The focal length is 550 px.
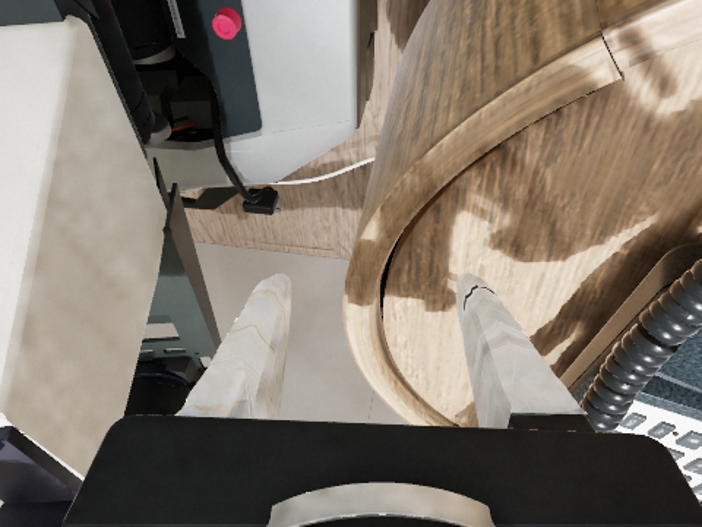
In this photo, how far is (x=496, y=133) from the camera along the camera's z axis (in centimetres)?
17.5

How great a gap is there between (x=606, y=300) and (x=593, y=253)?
3.3 cm

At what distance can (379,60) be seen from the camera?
0.793 m

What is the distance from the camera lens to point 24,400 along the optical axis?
0.239m

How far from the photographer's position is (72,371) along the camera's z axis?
28.4 centimetres

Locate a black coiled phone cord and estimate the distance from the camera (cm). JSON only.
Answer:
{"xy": [691, 292], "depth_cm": 17.5}

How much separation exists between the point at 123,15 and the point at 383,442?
595mm

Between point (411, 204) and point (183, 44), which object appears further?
point (183, 44)

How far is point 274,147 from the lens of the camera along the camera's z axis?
0.619 m

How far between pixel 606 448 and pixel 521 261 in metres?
0.146

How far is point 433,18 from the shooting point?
0.267 meters

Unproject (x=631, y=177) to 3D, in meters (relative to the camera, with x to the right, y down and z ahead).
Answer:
(0.097, -0.030, 0.189)

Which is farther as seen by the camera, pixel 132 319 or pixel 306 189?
pixel 306 189

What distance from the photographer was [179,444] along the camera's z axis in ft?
0.314

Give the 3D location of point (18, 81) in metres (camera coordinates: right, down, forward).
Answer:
(-0.185, -0.101, 0.308)

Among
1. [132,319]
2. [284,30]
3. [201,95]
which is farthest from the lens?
[201,95]

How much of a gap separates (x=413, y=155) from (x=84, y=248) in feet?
0.683

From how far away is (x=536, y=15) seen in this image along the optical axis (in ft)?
0.583
